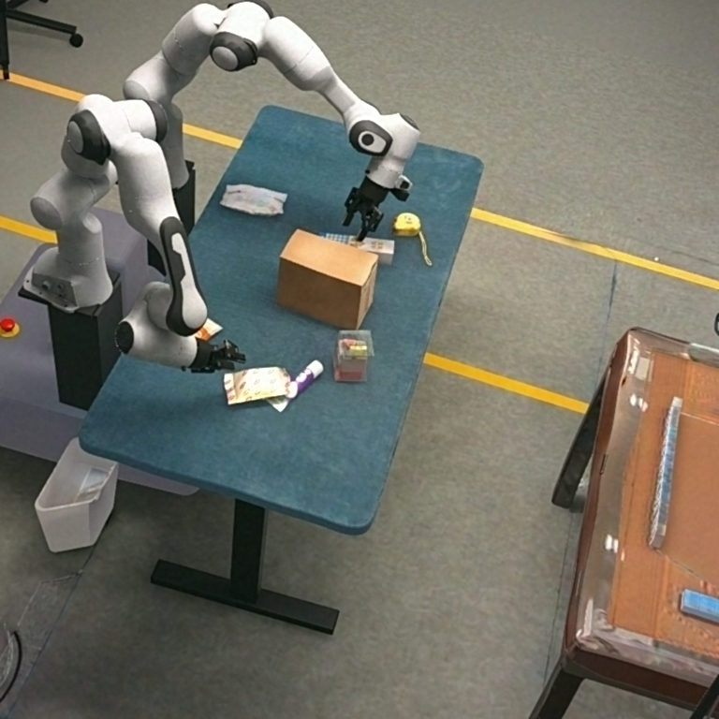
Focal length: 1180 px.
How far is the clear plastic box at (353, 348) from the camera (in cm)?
291.5
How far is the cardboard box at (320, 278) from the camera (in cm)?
313.9
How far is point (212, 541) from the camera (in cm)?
346.8
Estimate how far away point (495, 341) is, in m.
4.142
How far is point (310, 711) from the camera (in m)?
3.154
